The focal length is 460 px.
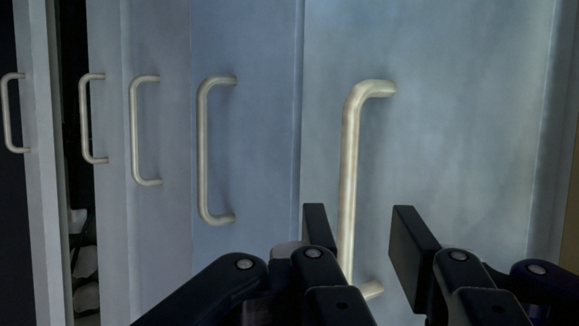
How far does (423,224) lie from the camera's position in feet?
0.490

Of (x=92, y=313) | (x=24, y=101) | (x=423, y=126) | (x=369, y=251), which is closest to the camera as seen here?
(x=423, y=126)

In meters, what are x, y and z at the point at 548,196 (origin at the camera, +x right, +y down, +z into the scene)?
(0.101, 0.013, 0.178)

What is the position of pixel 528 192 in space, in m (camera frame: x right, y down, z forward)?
(0.089, 0.011, 0.170)

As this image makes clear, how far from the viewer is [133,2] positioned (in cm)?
47.2

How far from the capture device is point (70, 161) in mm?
658

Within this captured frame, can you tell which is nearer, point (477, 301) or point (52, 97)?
point (477, 301)

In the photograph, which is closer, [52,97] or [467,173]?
[467,173]

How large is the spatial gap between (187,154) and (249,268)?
0.300 metres

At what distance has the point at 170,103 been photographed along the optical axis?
0.420 meters

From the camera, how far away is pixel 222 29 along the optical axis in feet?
1.088

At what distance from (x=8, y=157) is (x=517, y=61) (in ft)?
2.730

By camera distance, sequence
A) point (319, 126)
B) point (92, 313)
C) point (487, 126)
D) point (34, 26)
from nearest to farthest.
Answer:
point (487, 126), point (319, 126), point (34, 26), point (92, 313)

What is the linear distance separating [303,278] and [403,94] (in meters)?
0.128

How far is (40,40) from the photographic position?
0.560m

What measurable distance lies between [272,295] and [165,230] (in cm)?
36.4

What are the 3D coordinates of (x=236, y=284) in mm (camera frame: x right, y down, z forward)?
(-13, 29, 108)

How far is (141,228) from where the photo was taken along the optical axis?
1.681ft

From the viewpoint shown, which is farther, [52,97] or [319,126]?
[52,97]

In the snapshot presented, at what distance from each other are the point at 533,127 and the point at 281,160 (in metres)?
0.152

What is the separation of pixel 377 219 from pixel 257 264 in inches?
4.98

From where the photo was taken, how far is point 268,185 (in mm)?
300

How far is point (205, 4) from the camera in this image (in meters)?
0.350
